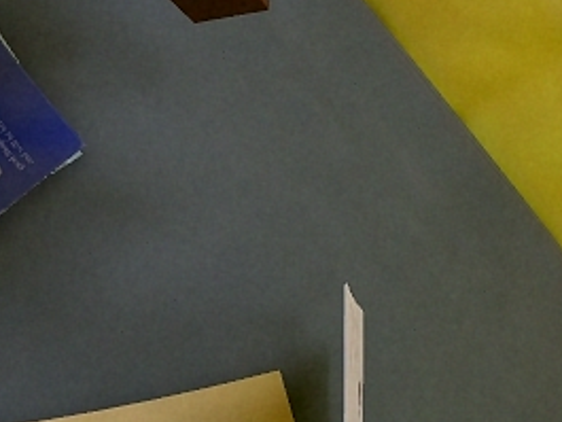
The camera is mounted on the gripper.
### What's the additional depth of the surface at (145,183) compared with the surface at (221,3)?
Approximately 9.8 cm

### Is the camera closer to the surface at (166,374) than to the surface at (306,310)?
Yes

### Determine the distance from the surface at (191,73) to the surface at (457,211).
Approximately 16.6 cm

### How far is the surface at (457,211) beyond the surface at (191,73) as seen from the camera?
Approximately 6.0 cm

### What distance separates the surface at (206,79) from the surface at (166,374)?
Approximately 13.5 cm

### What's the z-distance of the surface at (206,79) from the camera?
Approximately 29.5 cm

